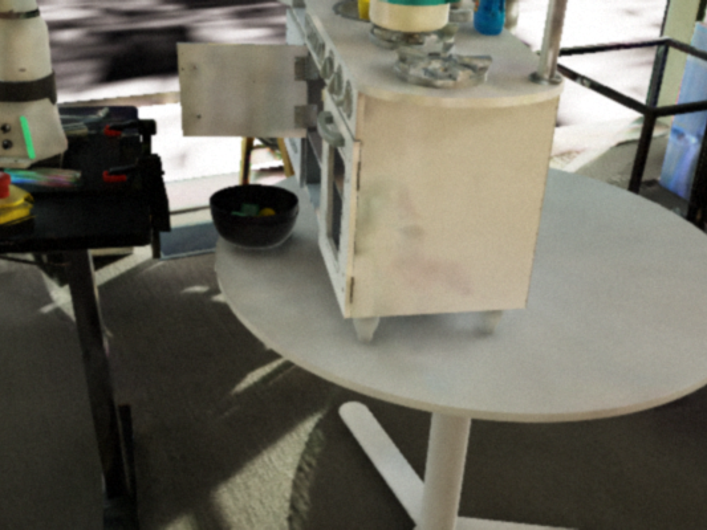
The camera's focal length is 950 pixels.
depth check: the surface at column 640, row 168 beyond the black bowl at column 289, row 200? Write 1 for yes and 0 for no.
1
Give the 3D distance separating the black bowl at column 289, row 200 and the white toy kitchen at column 438, row 176.
0.53 meters.
Need the farther of the white toy kitchen at column 438, row 176 and the surface at column 108, row 115 from the camera.
The surface at column 108, row 115.
How much is the distance from the stop button at column 1, row 200 to the blue bottle at column 488, row 20?
0.81 meters.
